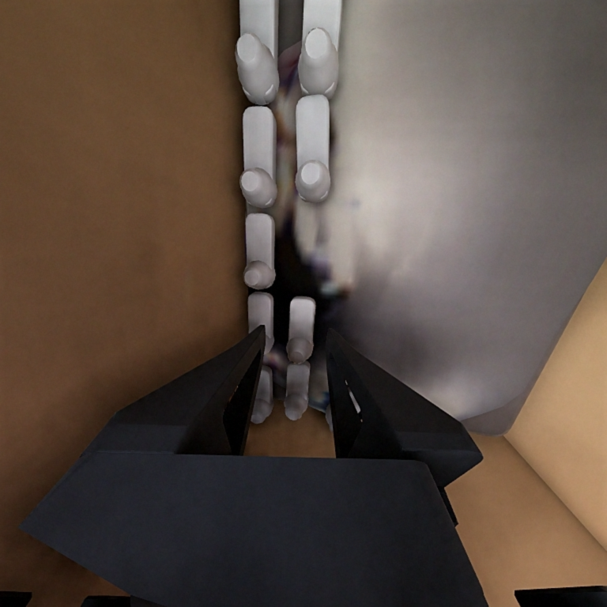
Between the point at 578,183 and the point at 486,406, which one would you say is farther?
the point at 486,406

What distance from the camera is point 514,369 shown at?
0.124 meters

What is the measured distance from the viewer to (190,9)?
69mm

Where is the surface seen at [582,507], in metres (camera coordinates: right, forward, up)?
(0.161, 0.108, -0.117)

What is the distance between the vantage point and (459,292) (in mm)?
115

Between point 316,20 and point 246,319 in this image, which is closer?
point 316,20

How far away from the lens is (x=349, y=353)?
3.16 inches

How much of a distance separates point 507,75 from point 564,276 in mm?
105

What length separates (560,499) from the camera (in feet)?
0.385

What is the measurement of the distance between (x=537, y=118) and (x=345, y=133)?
0.088 m

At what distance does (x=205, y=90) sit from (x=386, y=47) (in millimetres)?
87

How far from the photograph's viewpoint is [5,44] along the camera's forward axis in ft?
0.109

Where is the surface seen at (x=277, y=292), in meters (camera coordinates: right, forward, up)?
(-0.019, 0.133, 0.008)

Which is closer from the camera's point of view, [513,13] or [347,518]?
[347,518]

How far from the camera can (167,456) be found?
0.036 m

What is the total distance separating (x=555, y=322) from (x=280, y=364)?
0.585 ft

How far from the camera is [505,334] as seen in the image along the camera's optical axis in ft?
0.388
